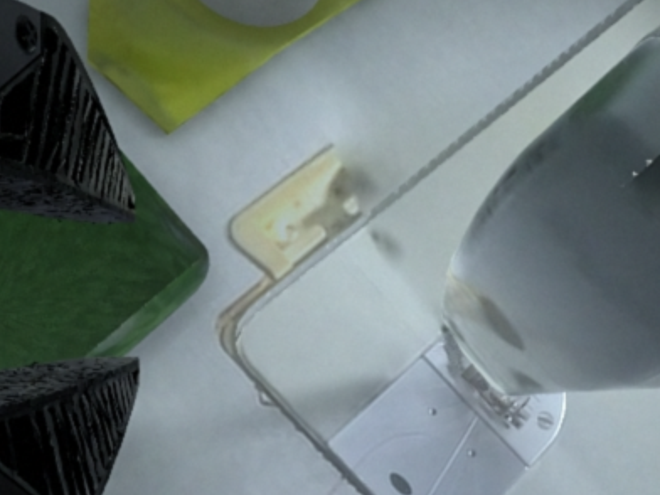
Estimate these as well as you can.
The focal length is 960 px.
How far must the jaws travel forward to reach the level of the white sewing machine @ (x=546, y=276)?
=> 4.5 centimetres.
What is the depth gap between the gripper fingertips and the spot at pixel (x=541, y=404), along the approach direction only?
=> 20.7 centimetres.
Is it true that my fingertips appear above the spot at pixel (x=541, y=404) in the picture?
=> Yes.
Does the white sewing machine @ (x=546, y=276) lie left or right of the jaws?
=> Right.
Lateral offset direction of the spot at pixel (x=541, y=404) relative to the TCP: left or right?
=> Right.
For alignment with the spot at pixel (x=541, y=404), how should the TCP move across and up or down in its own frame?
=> Right 8.1 centimetres / down 4.7 centimetres.
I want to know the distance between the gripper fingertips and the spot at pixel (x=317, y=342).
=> 17.9 centimetres.
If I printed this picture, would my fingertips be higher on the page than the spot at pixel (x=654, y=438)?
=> Yes.
